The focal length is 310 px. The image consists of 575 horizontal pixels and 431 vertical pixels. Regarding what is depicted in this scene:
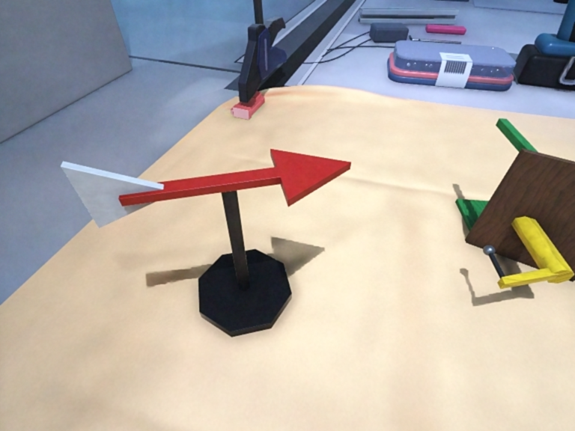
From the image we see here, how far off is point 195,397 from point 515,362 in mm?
196

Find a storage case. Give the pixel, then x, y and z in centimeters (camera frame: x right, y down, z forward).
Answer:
(460,66), at (26.4, -22.8, 47.2)

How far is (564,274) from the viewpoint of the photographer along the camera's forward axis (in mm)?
193

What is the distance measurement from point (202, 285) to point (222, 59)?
493mm

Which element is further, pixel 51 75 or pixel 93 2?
pixel 93 2

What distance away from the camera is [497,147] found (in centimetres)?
36.9

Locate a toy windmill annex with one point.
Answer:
[526, 203]

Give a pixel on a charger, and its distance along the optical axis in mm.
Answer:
(383, 35), 640 mm

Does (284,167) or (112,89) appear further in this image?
(112,89)

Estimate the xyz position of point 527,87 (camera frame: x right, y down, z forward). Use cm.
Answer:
(38.6, -20.7, 49.9)

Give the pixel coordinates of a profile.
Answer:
(445,16)

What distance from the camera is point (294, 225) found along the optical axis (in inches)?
10.82

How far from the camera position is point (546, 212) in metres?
0.216

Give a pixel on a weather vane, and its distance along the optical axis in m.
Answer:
(231,293), 0.217 m

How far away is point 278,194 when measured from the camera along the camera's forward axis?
0.304m

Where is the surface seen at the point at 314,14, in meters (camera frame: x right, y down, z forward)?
(0.070, -0.533, 0.821)

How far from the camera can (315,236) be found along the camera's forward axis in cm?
26.6

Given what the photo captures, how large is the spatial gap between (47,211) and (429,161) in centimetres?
38.9

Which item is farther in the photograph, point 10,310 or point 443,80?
point 443,80

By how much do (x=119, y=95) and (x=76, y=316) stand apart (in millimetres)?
367

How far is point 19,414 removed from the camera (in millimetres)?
171

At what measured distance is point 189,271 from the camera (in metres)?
0.239
